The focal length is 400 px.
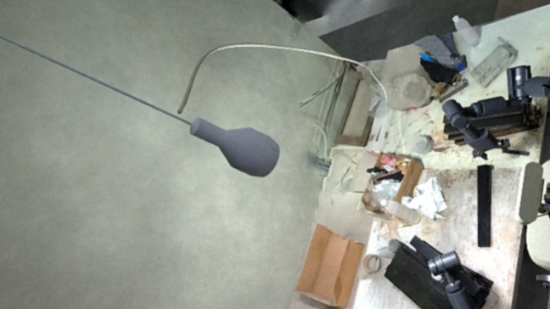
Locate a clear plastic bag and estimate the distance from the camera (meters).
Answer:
(396,91), 2.262 meters

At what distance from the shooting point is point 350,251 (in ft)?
7.089

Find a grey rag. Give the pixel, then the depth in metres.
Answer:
[432,46], 2.328 metres

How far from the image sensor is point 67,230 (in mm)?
1863

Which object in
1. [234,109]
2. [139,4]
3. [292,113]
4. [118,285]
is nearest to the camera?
[118,285]

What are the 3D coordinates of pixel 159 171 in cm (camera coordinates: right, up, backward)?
(-56.5, -9.2, -210.1)

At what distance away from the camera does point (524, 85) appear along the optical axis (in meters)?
1.349

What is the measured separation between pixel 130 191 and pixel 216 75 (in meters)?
0.772

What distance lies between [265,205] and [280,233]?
208 mm

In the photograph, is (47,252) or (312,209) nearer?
(47,252)

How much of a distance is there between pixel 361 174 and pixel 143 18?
4.794 ft

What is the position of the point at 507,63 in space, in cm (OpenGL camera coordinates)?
(117.0, 46.1, -190.5)

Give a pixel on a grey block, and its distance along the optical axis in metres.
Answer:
[491, 71], 1.938 metres

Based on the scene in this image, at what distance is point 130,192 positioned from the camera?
6.616 ft

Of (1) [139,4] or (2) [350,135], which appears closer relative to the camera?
(1) [139,4]

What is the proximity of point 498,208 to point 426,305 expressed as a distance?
546 millimetres

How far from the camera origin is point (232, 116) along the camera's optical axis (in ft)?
7.702

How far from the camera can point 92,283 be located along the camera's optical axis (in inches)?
74.84

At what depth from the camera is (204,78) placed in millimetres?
2264

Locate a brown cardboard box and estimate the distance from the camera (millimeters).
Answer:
[325,272], 2381 millimeters

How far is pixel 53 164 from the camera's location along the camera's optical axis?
1851 millimetres
